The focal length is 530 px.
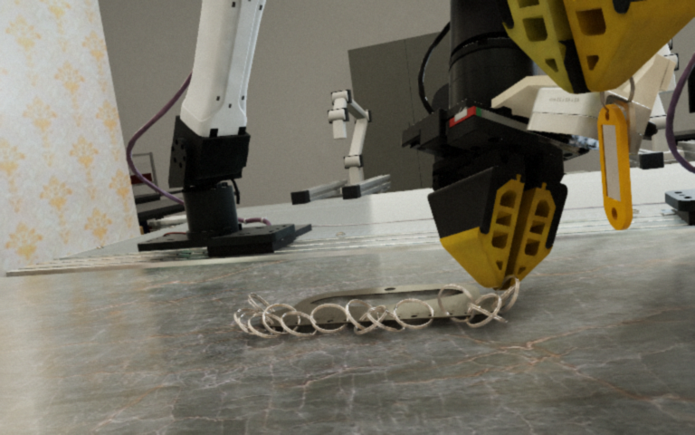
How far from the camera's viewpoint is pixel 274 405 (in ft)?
0.739

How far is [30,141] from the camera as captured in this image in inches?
31.53

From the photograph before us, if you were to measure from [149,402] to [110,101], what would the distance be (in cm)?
84.7

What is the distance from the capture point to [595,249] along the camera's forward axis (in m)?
0.420

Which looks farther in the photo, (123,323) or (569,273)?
(123,323)

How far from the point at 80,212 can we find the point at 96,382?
2.238ft

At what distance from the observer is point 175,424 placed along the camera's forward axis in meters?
0.220

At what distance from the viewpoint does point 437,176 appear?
34.1 cm

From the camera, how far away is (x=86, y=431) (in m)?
0.224

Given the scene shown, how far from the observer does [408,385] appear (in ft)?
0.746

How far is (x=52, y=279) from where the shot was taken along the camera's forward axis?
62.0 centimetres

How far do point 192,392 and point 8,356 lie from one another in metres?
0.175

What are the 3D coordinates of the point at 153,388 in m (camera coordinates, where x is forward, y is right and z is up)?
(0.261, -0.096, -0.084)

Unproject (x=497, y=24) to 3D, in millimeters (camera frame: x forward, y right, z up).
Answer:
(328, 93, 119)

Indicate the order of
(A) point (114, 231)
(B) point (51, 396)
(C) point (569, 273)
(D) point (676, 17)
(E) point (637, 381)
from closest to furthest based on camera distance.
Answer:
(D) point (676, 17) → (E) point (637, 381) → (B) point (51, 396) → (C) point (569, 273) → (A) point (114, 231)

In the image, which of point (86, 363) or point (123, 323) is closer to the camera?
point (86, 363)

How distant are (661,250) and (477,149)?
7.39 inches
